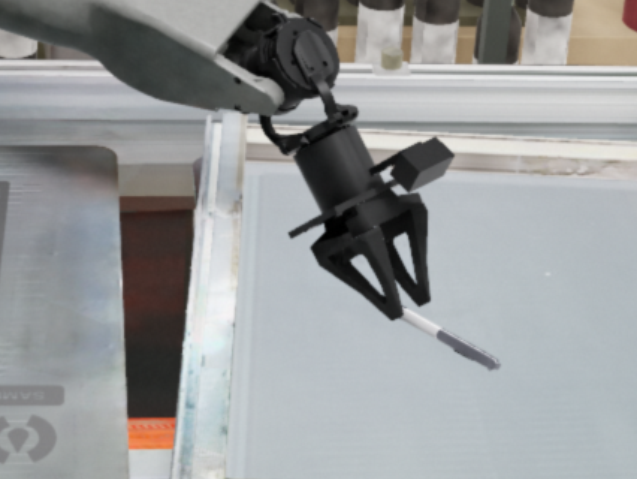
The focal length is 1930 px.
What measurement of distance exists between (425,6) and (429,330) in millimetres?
1896

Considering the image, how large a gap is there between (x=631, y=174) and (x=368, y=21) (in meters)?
1.624

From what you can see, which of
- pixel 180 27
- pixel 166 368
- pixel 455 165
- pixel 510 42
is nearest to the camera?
pixel 180 27

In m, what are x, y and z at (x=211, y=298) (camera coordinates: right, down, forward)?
(-0.085, 0.047, 1.539)

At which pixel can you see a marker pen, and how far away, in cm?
[444, 334], 153.6 cm

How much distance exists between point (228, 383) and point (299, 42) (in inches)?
11.22

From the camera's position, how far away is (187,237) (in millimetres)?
2117

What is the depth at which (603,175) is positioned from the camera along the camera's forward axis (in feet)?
5.875

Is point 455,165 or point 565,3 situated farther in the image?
point 565,3

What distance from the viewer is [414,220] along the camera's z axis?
155.6 cm

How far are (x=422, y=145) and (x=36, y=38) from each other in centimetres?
35.6

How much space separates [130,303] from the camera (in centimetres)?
214.5

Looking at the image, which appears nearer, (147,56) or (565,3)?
(147,56)

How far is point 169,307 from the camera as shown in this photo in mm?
2157

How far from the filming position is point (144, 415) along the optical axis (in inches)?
87.71

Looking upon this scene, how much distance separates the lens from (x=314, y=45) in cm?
154.2

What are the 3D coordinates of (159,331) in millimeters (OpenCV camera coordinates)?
(-179, 103, 2171)

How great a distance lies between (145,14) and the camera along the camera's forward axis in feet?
5.064
